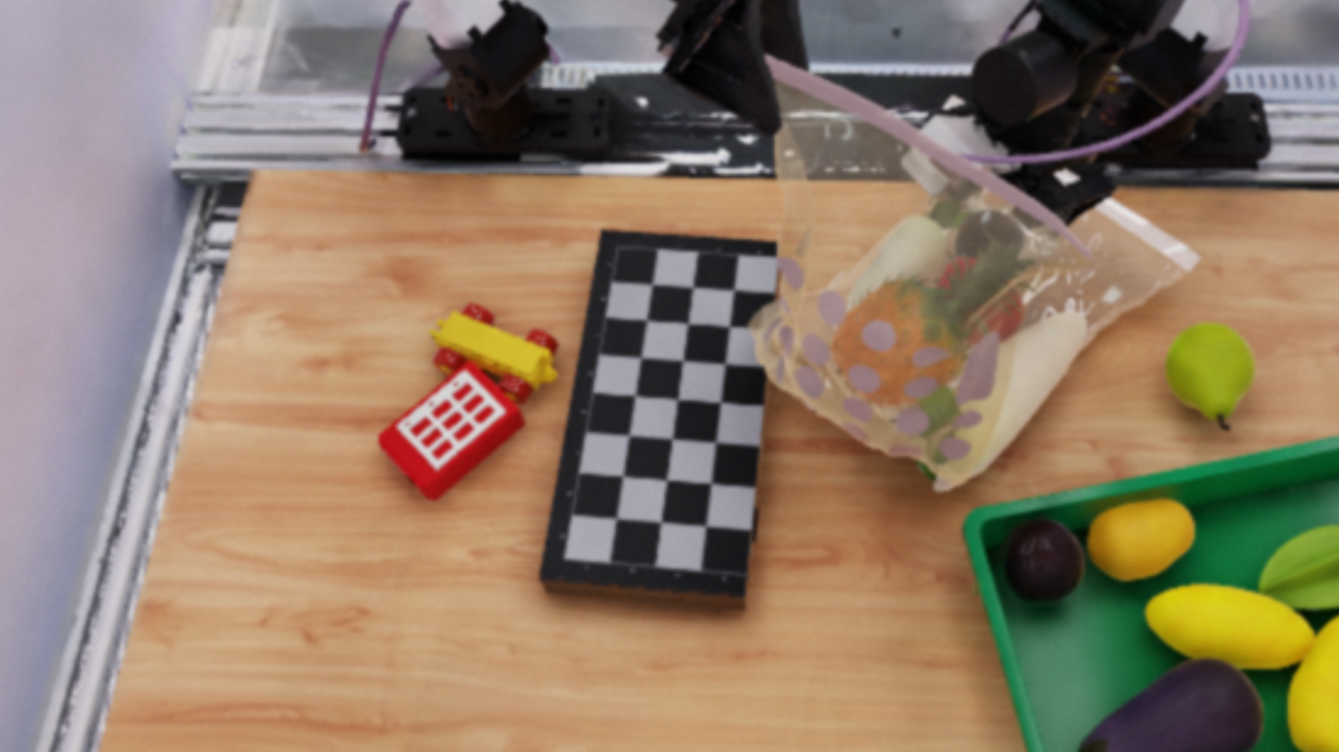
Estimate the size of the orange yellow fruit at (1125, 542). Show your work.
True size ≈ 8.2 cm
Opposite edges: (1087, 550), (1194, 528)
Size in pixels = sqrt((1194 - 1087)^2 + (550 - 528)^2) = 109 px
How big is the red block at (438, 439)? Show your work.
True size ≈ 10.5 cm
Opposite edges: (400, 473), (500, 388)
Size in pixels = sqrt((500 - 400)^2 + (473 - 388)^2) = 131 px
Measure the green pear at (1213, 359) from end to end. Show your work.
True size ≈ 7.3 cm
Opposite edges: (1190, 407), (1230, 327)
Size in pixels = sqrt((1230 - 1190)^2 + (407 - 327)^2) = 89 px
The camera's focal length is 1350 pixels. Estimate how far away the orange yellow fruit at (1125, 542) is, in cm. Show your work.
Distance from the camera = focal length * true size / size in pixels = 1350 * 8.2 / 109 = 101.6 cm
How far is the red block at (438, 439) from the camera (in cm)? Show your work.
Distance from the camera = focal length * true size / size in pixels = 1350 * 10.5 / 131 = 108.2 cm
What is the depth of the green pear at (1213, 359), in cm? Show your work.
Distance from the camera = focal length * true size / size in pixels = 1350 * 7.3 / 89 = 110.7 cm
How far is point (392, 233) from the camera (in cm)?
124.2
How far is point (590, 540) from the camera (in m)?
1.05
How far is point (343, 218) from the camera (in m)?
1.25
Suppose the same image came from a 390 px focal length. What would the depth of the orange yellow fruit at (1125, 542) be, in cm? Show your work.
Distance from the camera = focal length * true size / size in pixels = 390 * 8.2 / 109 = 29.3 cm
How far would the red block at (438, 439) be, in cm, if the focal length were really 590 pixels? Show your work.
Distance from the camera = focal length * true size / size in pixels = 590 * 10.5 / 131 = 47.3 cm
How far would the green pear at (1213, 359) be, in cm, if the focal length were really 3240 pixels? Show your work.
Distance from the camera = focal length * true size / size in pixels = 3240 * 7.3 / 89 = 265.8 cm
